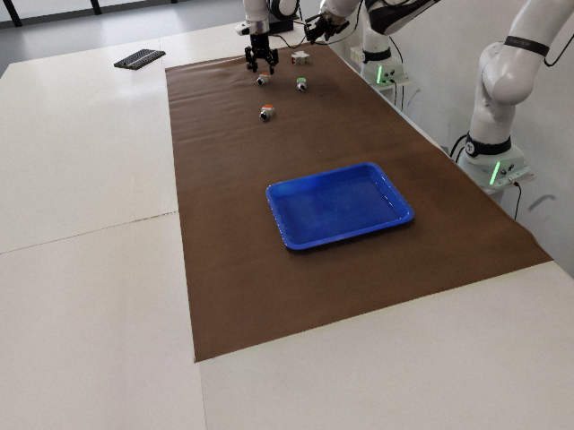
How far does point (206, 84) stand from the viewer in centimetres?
183.4

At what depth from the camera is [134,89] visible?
1.87 meters

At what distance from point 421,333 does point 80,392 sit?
0.67 metres

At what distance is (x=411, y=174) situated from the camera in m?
1.21

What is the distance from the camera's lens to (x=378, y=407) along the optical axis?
29.05 inches

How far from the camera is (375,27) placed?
1.05 metres

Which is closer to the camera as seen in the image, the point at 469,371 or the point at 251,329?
the point at 469,371

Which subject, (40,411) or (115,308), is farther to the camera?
(115,308)

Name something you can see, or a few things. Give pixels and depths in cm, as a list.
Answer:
- blue tray (354, 202): 113.6 cm
- dark gray slab (132, 62): 208.3 cm

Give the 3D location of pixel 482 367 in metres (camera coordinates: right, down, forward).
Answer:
(0.361, 0.282, 0.774)

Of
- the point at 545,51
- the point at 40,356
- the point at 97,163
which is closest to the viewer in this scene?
the point at 40,356

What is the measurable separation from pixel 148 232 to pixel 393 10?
0.83 meters

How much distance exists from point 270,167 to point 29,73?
162.2 centimetres

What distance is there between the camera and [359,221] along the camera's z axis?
1.08m

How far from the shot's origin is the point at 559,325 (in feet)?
2.70

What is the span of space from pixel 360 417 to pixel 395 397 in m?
0.07

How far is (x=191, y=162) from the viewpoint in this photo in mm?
1359

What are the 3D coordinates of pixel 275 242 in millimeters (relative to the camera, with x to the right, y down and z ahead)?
(-28, 69, 1053)
